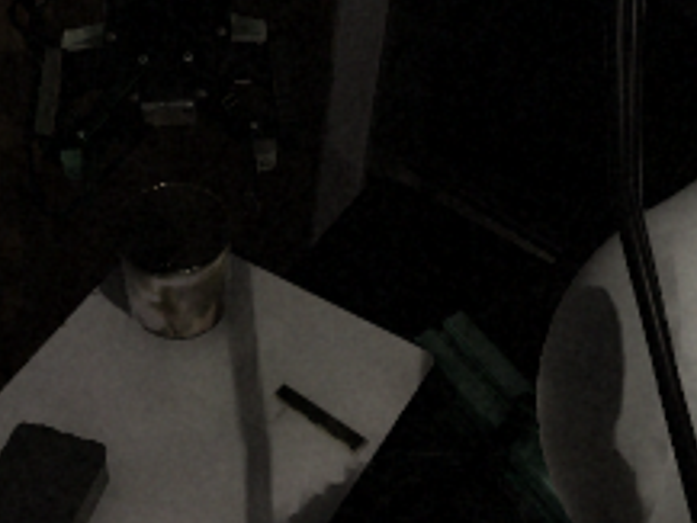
(1) does the metal container located at x=158, y=232 sit further than 110 centimetres away from the lens
Solution: no
(2) For the surface at x=358, y=11 and the surface at x=319, y=319, whose distance to the camera is larger?
Solution: The surface at x=358, y=11 is farther.
(3) The surface at x=435, y=357 farther than the surface at x=647, y=418 by? Roughly is fine.
Solution: 44 centimetres, approximately.
